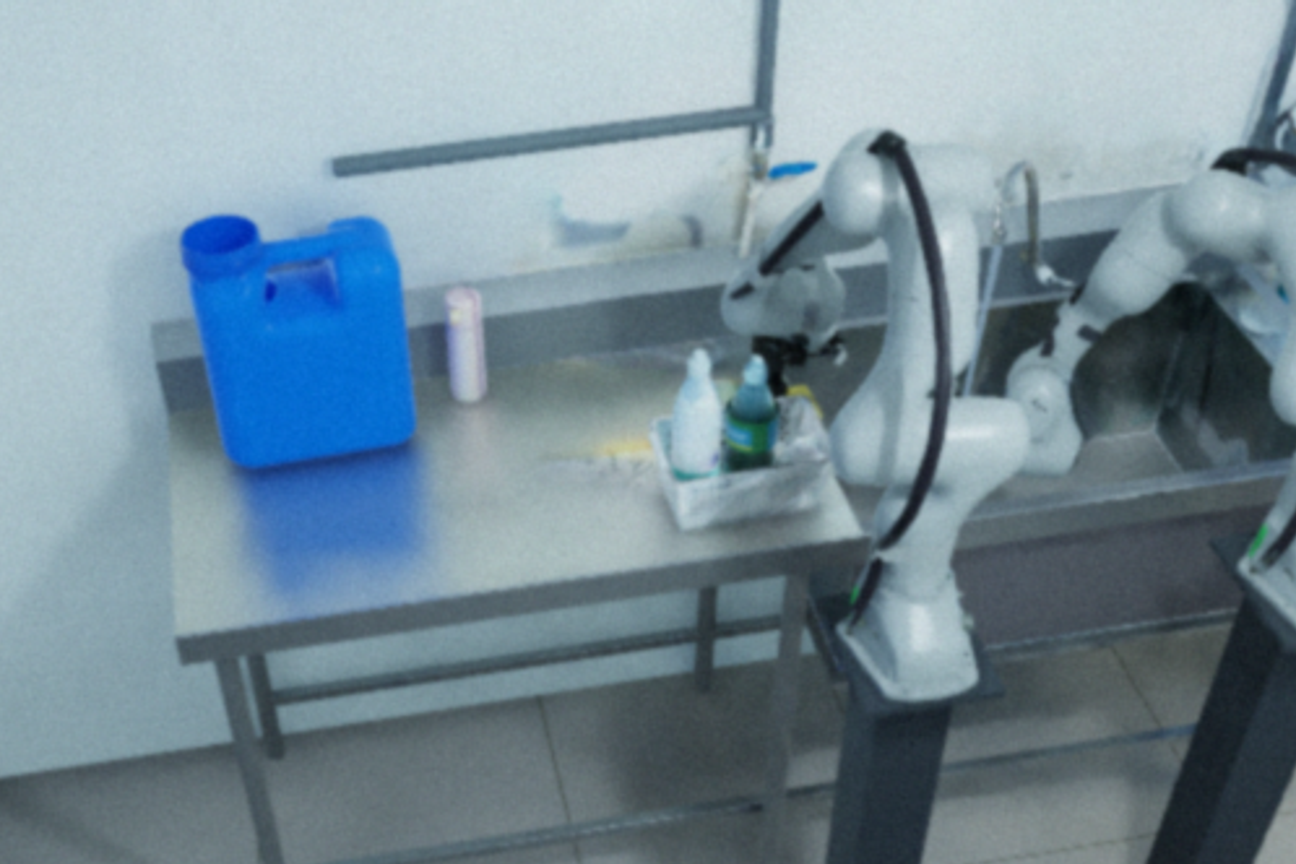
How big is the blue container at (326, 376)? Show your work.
Physical span ≈ 36.9 cm
Edge pixels: (287, 239), (322, 457)
Span in the image = √((322 − 287)² + (457 − 239)²) = 221 px
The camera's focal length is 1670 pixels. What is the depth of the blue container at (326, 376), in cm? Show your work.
Distance = focal length × physical span ÷ span in the image = 1670 × 36.9 ÷ 221 = 278.8 cm
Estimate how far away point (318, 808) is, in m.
3.414
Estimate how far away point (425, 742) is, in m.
3.526
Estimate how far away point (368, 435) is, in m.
2.755
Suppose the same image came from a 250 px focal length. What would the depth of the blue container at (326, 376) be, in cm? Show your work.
Distance = focal length × physical span ÷ span in the image = 250 × 36.9 ÷ 221 = 41.7 cm
